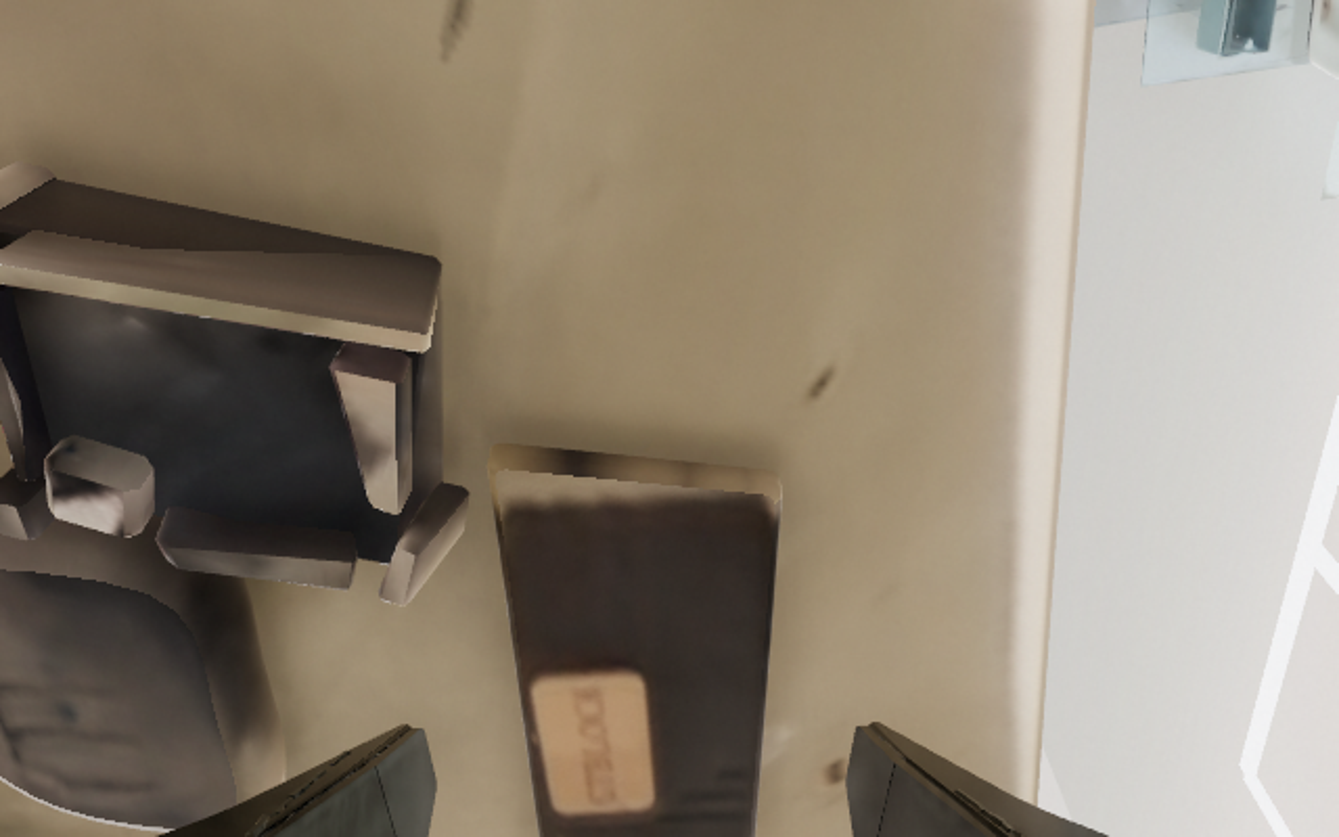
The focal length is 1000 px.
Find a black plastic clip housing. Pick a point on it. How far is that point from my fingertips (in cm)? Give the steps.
Where the fingertips would meet: at (637, 711), depth ≈ 11.4 cm
Black plastic clip housing: at (227, 360), depth ≈ 9.3 cm
Forward = object depth - fingertip depth = 9.3 - 11.4 = -2.1 cm
Right of the fingertips ≈ -3.8 cm
Down from the fingertips ≈ -3.9 cm
Distance = √(forward² + right² + down²) = √((-2.1)² + (-3.8)² + (-3.9)²) = 5.8 cm
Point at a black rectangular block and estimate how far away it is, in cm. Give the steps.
Pixel: (622, 670)
Edges: (510, 640), (772, 640)
Size in pixels = 772 - 510 = 262 px
Actual size ≈ 3.3 cm
Depth = focal length · actual size / size in pixels = 1000 · 3.3 / 262 = 12.6 cm
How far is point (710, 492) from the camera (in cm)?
11.2
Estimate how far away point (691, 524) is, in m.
0.114
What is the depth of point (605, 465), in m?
0.111
